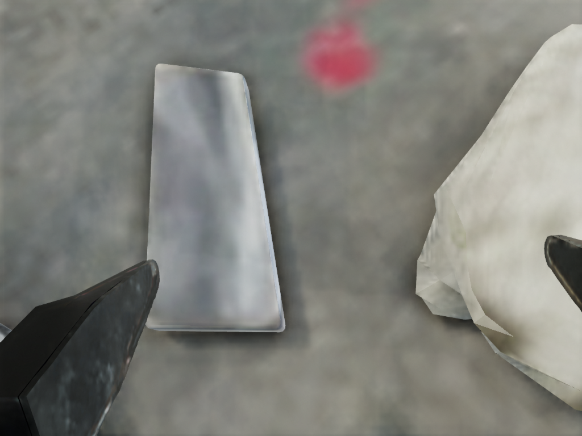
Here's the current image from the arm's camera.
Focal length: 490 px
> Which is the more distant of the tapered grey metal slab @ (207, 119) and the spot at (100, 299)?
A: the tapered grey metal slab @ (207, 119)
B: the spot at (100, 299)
A
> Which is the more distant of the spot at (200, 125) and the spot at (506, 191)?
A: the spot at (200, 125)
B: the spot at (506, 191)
A
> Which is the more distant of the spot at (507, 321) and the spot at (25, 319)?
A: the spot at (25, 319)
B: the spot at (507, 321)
B
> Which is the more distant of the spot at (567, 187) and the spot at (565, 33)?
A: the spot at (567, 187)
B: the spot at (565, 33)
B
